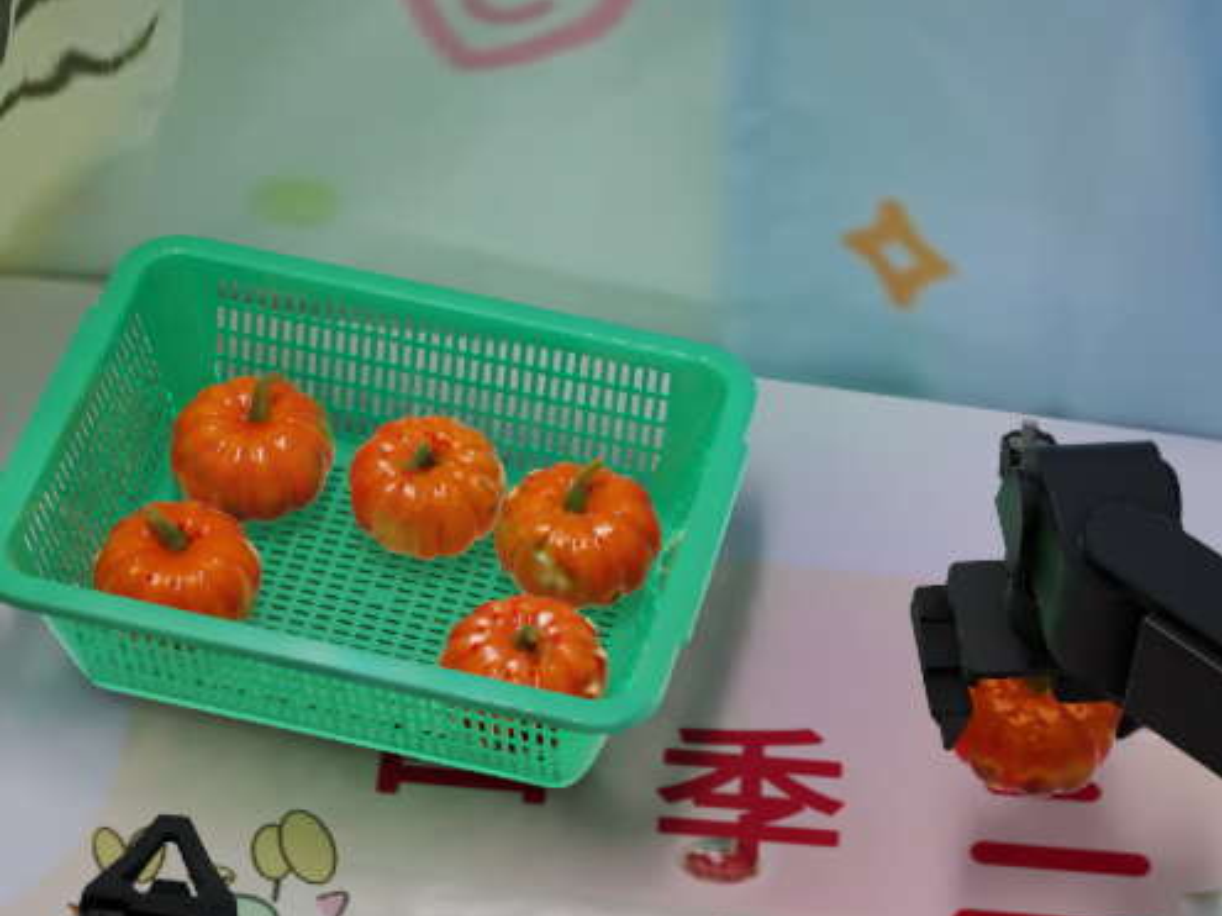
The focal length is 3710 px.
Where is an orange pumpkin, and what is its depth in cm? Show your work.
Position in the image: (272, 425)
Opposite edges: (170, 462), (332, 437)
Size in pixels = √((332 - 170)² + (462 - 437)²) = 164 px
Physical size ≈ 8.7 cm
Distance from the camera = focal length · physical size / size in pixels = 3710 · 8.7 / 164 = 196.8 cm
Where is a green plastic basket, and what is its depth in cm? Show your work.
Position in the image: (665, 618)
Opposite edges: (24, 431), (708, 583)
Size in pixels = √((708 - 24)² + (583 - 431)²) = 701 px
Physical size ≈ 35.8 cm
Distance from the camera = focal length · physical size / size in pixels = 3710 · 35.8 / 701 = 189.5 cm
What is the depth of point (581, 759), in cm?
185.9
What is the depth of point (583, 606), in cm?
194.4
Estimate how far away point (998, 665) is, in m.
1.73
